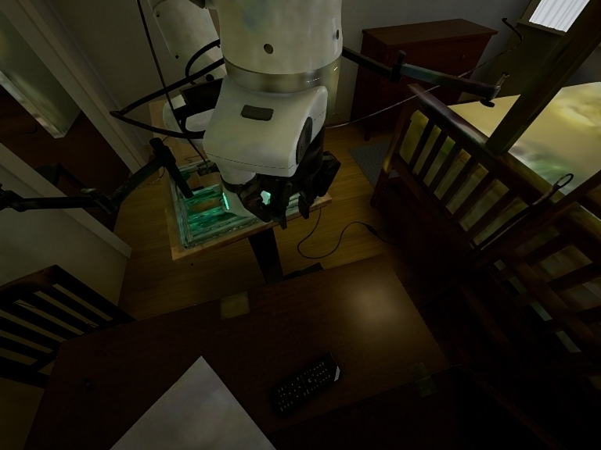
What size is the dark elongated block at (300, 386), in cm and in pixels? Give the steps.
Real span ≈ 16.1 cm
Edge pixels: (274, 404), (336, 363)
Apparent span = √((336 − 274)² + (404 − 363)²) = 74 px
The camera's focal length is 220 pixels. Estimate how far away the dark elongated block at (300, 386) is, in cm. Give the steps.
Distance = focal length × real span / apparent span = 220 × 16.1 / 74 = 47.9 cm
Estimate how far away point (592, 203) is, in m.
0.549
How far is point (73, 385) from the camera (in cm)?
54.2
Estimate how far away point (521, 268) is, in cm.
76.0
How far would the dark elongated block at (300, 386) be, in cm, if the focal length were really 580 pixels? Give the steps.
Distance = focal length × real span / apparent span = 580 × 16.1 / 74 = 126.2 cm
